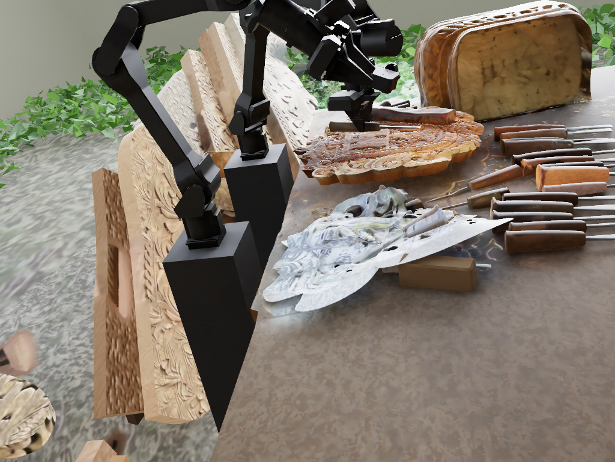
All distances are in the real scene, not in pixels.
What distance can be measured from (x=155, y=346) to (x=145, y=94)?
3.426 feet

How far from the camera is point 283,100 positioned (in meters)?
3.194

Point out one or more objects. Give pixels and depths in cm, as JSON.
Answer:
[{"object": "crumpled silvery sheets", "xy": [381, 200], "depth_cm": 108.6}, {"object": "carved wooden block", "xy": [228, 110], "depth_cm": 319.1}, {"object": "brown handled chisel", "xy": [516, 170], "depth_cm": 117.4}]

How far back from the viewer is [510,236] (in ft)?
3.076

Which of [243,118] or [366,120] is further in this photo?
[243,118]

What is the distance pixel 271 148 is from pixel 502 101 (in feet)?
1.947

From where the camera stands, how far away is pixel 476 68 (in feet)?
4.681

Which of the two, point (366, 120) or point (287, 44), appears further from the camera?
point (366, 120)

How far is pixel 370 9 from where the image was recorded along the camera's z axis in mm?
1206

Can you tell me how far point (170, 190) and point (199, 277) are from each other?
1147 millimetres

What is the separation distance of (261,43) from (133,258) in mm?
936

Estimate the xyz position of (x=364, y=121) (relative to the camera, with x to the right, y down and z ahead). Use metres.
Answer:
(0.123, -0.233, 1.309)

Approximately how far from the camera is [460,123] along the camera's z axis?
1320 mm

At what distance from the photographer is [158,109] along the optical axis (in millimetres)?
1075

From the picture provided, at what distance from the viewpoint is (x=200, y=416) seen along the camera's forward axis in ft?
6.395

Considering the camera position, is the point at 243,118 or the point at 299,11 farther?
the point at 243,118

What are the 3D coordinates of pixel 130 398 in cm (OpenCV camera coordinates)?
(-55.4, 52.4, 191.8)

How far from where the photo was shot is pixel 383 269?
3.142ft
